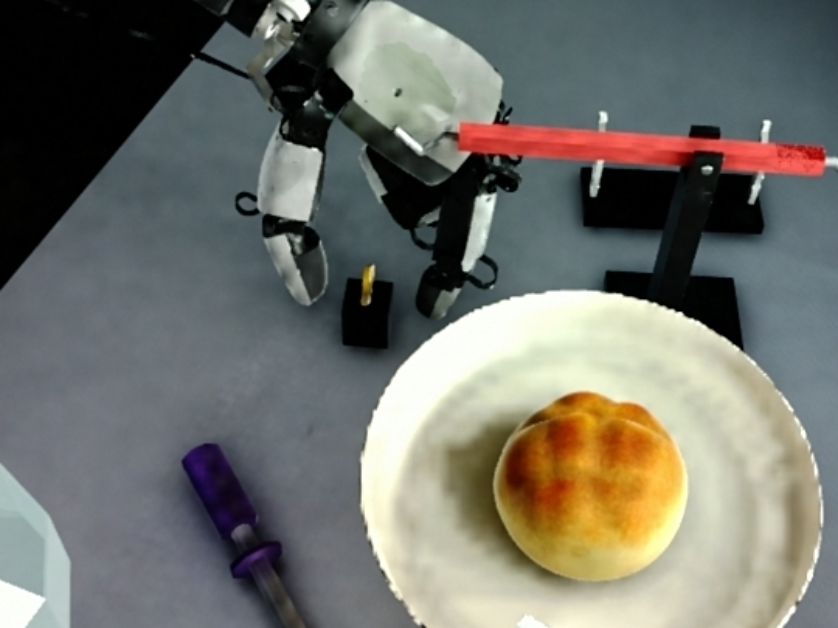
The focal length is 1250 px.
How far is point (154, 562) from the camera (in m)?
0.60
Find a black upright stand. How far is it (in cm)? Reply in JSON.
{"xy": [686, 228], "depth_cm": 62.4}
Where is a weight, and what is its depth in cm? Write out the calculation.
Location: (367, 327)
Endpoints: (342, 306), (392, 306)
Size in pixels = 392 - 342 = 50 px
True size: about 2.6 cm
Distance from the camera = focal length * true size / size in pixels = 1250 * 2.6 / 50 = 65.0 cm
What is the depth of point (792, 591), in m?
0.51
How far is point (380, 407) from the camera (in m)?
0.54
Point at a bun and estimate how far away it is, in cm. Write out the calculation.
Location: (562, 472)
Endpoints: (498, 462), (682, 511)
Size in pixels = sqrt((682 - 498)^2 + (511 - 462)^2) = 190 px
True size: about 7.9 cm
Distance from the camera = focal length * true size / size in pixels = 1250 * 7.9 / 190 = 52.0 cm
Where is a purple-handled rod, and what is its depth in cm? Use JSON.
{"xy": [239, 510], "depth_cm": 59.2}
